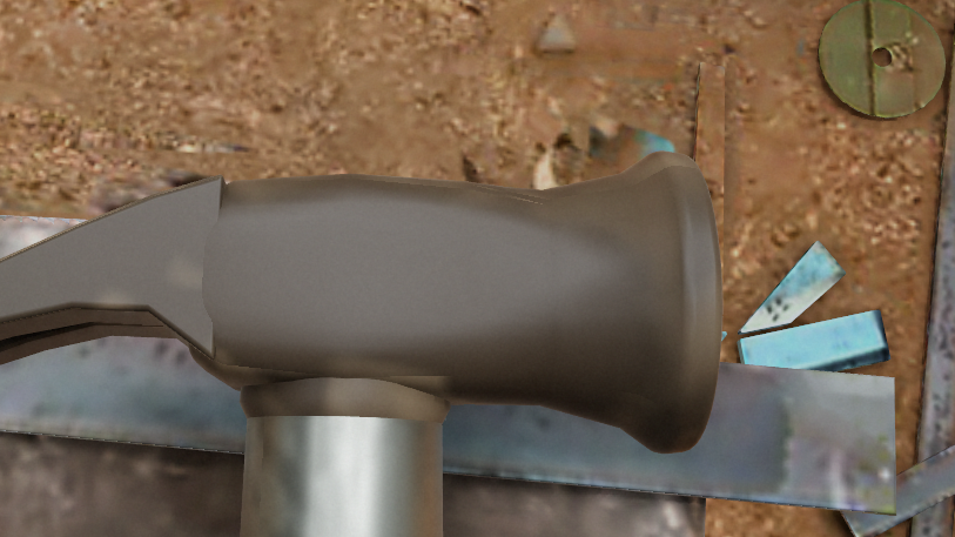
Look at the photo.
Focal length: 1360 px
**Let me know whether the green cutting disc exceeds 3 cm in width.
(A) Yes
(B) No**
A

